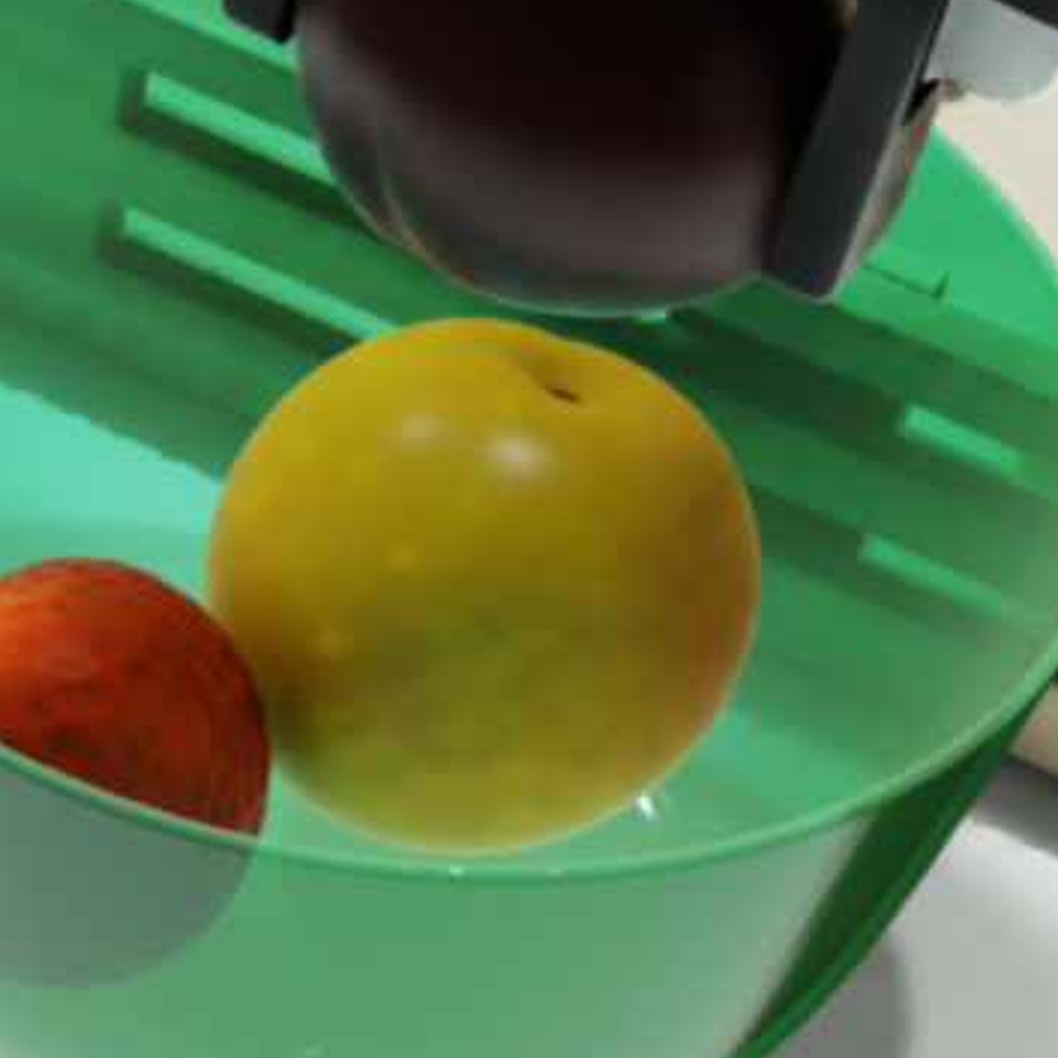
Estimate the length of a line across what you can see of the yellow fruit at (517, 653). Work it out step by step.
Physical size: about 5.9 cm
Opposite edges: (384, 333), (590, 826)
Size in the image = sqrt((590 - 384)^2 + (826 - 333)^2) = 534 px
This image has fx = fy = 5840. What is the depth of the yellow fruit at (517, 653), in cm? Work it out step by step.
Depth = focal length * physical size / size in the image = 5840 * 5.9 / 534 = 64.5 cm
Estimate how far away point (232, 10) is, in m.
0.549
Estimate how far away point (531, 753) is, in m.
0.630
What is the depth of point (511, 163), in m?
0.528
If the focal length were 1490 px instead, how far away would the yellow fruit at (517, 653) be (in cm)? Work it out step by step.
Depth = focal length * physical size / size in the image = 1490 * 5.9 / 534 = 16.5 cm
